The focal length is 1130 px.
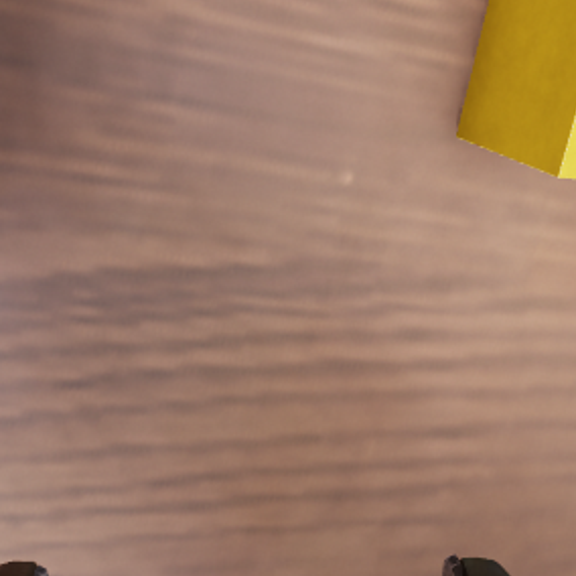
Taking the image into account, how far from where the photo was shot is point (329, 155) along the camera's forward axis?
27.0 centimetres

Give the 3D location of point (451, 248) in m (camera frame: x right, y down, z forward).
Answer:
(0.042, -0.010, 0.296)

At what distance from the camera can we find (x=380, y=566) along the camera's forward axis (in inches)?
12.81

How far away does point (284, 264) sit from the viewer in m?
0.275

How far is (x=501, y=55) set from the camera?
0.270m

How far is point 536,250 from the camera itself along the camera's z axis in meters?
0.310

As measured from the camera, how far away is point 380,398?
303mm

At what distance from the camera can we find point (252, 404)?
0.285 meters

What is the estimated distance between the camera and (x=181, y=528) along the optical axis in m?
0.288

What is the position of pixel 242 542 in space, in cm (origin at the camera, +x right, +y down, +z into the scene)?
(-1.2, 6.8, 29.9)

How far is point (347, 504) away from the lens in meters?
0.311

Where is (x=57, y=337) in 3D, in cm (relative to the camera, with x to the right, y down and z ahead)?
(-5.2, 1.1, 25.4)
